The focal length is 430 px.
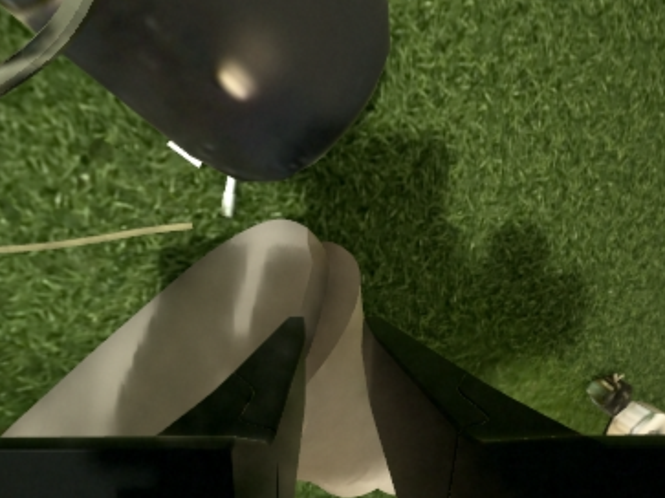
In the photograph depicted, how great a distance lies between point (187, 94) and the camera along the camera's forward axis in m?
0.136

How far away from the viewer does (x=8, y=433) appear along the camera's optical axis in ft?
0.571

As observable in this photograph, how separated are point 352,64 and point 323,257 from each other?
70 millimetres

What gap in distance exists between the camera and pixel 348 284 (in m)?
0.147

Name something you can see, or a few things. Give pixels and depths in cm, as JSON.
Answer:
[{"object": "power cord", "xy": [10, 74], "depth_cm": 10.1}]

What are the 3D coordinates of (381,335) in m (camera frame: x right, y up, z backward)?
(0.010, -0.019, -0.093)

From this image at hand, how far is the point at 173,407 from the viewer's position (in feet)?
0.455

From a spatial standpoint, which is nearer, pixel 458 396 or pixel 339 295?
pixel 458 396

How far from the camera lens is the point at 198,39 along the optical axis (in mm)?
129

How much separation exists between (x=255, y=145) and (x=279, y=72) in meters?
0.026

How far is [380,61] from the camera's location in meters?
0.163

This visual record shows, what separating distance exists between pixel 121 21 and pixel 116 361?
4.97 inches

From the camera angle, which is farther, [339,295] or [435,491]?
[339,295]

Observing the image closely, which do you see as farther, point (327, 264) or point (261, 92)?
point (327, 264)

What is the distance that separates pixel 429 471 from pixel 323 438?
9.6 centimetres

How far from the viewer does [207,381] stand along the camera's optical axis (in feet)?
0.455

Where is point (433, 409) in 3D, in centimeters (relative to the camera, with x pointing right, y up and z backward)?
(1.5, -2.4, -6.6)

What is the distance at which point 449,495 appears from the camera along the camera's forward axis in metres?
0.063
